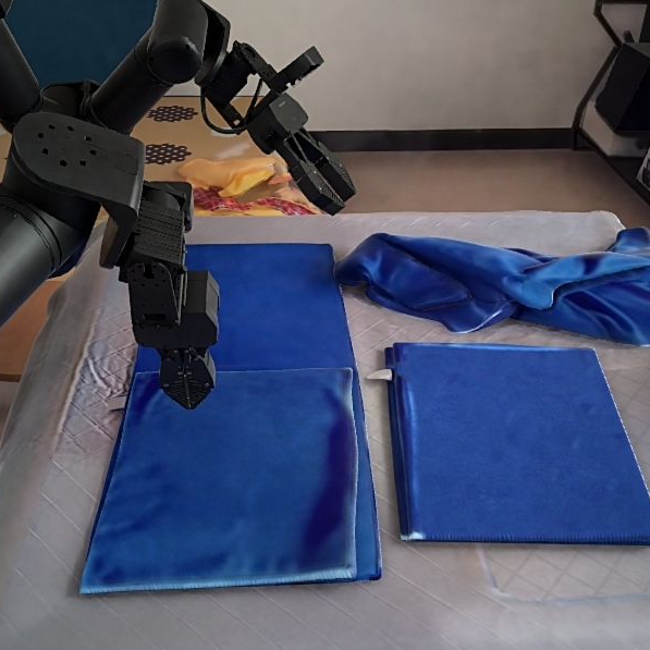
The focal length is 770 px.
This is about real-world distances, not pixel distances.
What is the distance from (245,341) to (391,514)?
0.355 m

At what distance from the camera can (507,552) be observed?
30.64 inches

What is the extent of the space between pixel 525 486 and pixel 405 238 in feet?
1.642

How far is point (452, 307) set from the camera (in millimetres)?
1140

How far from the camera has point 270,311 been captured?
3.718 ft

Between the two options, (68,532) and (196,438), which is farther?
(196,438)

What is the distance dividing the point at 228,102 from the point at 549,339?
58.8 centimetres

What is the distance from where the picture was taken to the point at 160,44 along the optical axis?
104.9 centimetres

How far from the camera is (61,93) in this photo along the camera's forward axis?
1.208 metres

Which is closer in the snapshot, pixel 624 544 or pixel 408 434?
pixel 624 544

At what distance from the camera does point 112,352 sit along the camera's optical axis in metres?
1.037

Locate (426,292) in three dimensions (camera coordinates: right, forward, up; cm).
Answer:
(15.0, 114.3, 4.8)

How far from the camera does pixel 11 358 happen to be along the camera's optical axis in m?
1.568

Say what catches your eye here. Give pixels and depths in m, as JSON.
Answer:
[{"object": "folded blue towel", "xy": [461, 409], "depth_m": 0.943}, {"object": "crumpled blue towel", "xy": [629, 289], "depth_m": 1.142}, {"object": "yellow cloth", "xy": [196, 171], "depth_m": 2.481}]

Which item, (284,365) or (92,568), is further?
(284,365)

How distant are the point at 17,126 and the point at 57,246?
0.300 feet

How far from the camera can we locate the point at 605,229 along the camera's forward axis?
1366 millimetres

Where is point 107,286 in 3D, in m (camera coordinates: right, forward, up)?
(-0.332, 1.173, 0.058)
